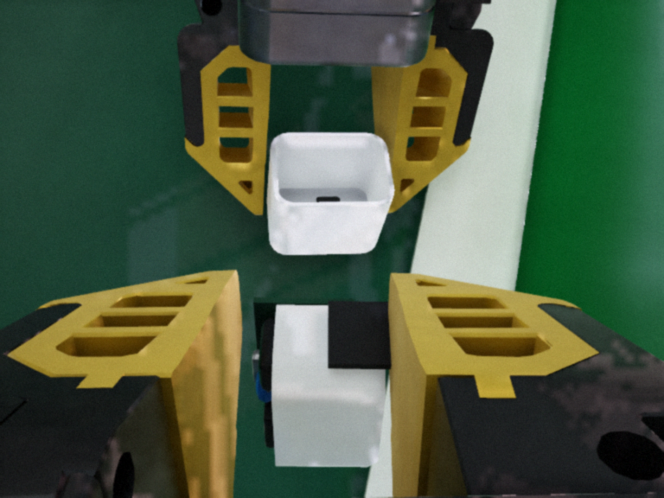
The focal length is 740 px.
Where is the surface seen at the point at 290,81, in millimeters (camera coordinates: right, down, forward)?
(-18, -72, 317)

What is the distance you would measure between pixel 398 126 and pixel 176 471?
0.170 metres

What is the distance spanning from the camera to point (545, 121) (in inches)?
13.06

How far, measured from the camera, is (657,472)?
0.218 ft

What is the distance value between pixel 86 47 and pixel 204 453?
0.261 meters

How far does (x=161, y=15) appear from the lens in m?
0.323

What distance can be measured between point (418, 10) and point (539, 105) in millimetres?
185

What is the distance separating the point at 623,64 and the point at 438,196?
12.4cm

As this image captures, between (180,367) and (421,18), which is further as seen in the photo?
(421,18)

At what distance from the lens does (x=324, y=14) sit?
0.493 ft

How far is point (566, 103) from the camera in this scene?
1.104ft

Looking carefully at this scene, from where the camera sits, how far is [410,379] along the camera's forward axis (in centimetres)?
9.0

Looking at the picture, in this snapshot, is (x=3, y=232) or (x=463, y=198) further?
(x=463, y=198)

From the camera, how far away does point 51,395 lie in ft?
0.227

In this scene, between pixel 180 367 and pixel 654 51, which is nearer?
pixel 180 367

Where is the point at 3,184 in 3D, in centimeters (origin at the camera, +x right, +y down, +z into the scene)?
(-12.8, -2.5, 28.6)

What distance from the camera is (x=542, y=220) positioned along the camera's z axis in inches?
12.32

